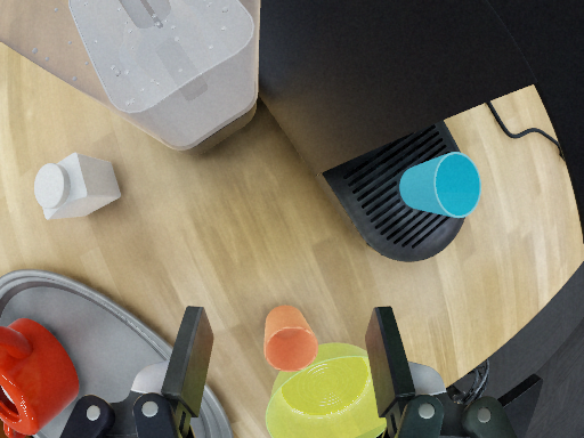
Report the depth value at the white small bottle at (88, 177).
~16.0 cm.
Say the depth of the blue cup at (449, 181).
~18.5 cm.
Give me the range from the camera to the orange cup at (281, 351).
~20.3 cm.
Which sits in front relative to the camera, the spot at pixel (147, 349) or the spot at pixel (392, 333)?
The spot at pixel (392, 333).
